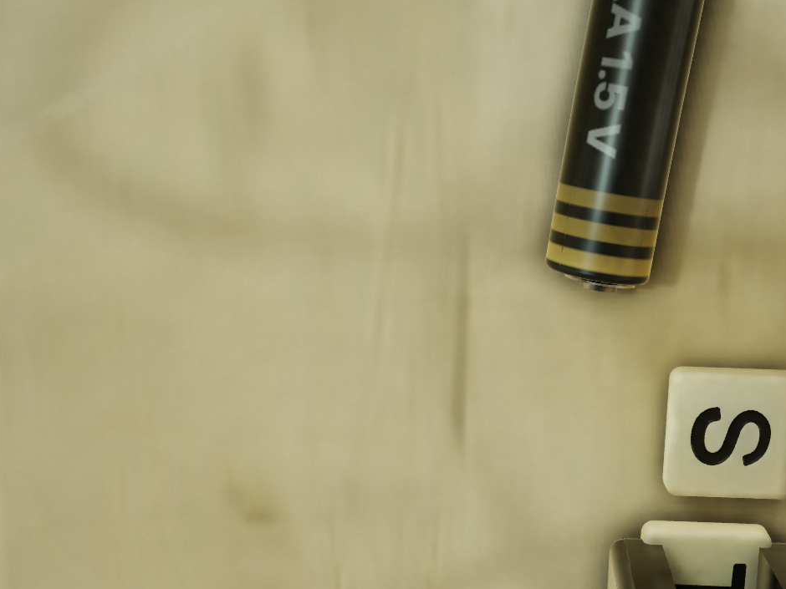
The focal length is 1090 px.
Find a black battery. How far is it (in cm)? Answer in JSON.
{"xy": [628, 43], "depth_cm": 13.9}
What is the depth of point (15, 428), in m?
0.165
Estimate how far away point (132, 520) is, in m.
0.168
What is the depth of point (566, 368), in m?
0.162
